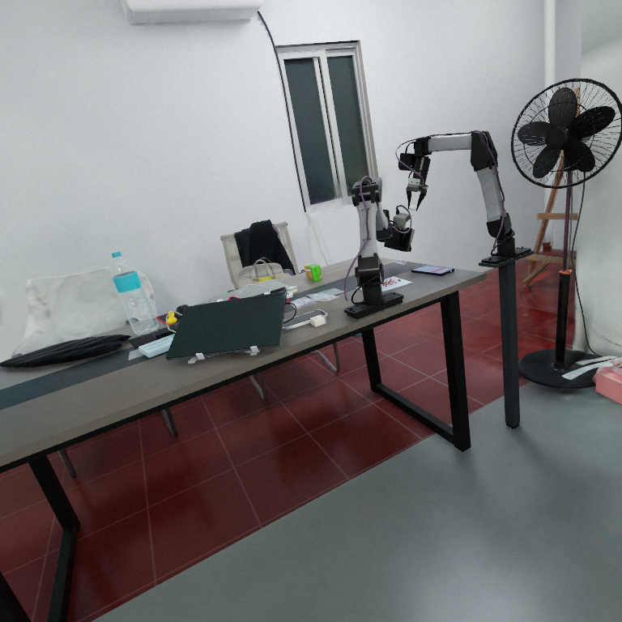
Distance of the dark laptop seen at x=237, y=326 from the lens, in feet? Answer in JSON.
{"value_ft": 3.9}

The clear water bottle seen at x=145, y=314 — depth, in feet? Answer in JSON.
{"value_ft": 4.9}

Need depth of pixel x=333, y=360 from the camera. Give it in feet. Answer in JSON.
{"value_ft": 8.9}

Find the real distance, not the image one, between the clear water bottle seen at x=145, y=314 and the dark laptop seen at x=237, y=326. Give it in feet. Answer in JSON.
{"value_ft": 1.7}

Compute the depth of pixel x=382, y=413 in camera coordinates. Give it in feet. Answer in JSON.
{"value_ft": 6.7}

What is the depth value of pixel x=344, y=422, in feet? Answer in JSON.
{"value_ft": 6.7}

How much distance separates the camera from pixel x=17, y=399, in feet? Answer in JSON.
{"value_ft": 3.8}

